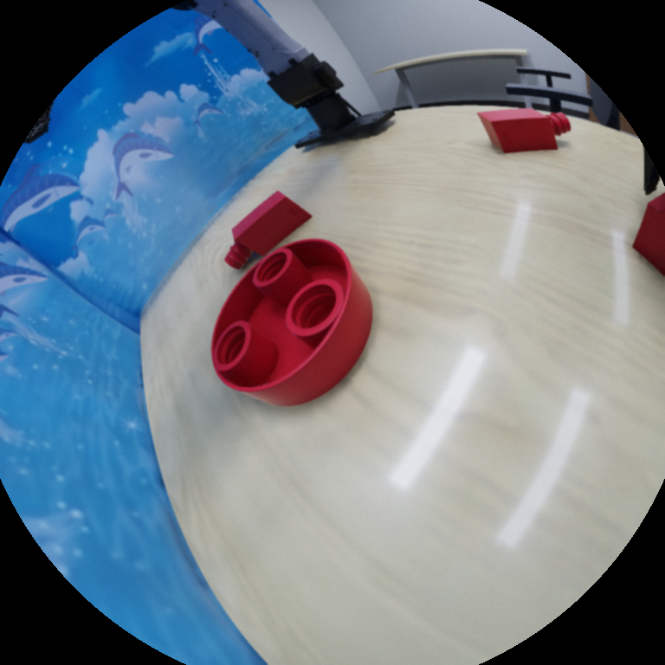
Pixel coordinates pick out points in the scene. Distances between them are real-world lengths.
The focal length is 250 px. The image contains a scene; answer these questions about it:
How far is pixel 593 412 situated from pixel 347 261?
0.136 metres

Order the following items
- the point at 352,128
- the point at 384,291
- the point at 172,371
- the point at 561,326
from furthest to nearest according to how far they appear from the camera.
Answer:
the point at 352,128 > the point at 172,371 > the point at 384,291 > the point at 561,326

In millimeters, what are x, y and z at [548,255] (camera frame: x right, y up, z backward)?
(118, 43, -96)

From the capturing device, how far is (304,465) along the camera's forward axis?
112mm

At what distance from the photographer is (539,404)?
74mm

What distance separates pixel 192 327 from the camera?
242 millimetres

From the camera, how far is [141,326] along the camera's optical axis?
0.375 meters

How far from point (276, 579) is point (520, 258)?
0.216 m

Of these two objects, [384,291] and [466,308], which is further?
[384,291]

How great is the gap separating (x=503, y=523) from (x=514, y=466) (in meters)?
0.024

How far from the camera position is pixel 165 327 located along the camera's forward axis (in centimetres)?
29.2

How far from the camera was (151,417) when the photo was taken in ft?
0.687

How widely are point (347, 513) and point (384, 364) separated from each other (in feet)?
0.240

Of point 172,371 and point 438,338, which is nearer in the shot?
point 438,338

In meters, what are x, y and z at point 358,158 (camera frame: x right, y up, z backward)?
(0.033, 0.216, -0.257)

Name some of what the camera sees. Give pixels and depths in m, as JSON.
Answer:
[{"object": "red round tabletop", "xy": [323, 325], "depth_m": 0.109}, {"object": "red leg", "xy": [513, 138], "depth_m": 0.129}]

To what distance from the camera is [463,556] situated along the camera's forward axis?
0.195ft

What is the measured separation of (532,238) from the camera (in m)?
0.105
